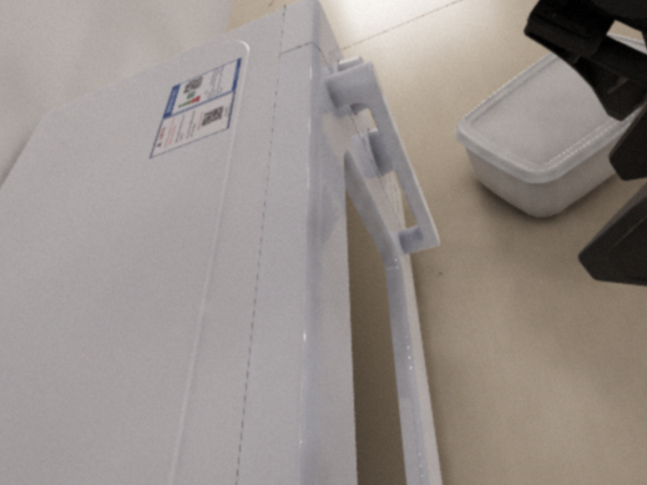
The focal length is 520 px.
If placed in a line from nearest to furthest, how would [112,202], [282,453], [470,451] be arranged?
1. [282,453]
2. [112,202]
3. [470,451]

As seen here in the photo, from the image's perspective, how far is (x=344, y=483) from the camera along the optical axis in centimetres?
20.6

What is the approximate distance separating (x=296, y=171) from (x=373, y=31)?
2.196ft

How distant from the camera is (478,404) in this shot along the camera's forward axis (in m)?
0.428

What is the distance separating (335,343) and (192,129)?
0.654 feet

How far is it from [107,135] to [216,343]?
256 millimetres

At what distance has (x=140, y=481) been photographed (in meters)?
0.200

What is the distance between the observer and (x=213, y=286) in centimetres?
25.4

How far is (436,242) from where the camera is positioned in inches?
19.06

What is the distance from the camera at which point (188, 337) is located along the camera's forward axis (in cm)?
23.8

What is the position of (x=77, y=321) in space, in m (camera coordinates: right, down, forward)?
(-0.133, 0.043, 0.278)

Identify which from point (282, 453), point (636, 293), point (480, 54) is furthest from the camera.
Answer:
point (480, 54)

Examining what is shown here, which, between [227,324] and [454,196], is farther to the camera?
[454,196]

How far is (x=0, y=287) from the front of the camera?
333mm

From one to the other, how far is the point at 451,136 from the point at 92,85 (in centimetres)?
44.7

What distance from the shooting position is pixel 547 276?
0.474m

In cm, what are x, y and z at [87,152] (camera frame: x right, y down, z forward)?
(-18.6, -7.1, 40.7)

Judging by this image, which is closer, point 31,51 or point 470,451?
point 470,451

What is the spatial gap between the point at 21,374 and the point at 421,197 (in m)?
0.319

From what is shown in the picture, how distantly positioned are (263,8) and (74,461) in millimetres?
1085

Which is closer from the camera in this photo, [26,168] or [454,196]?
[26,168]

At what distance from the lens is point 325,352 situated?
22.4 cm

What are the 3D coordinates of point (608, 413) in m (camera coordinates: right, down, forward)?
(0.208, 0.125, 0.388)
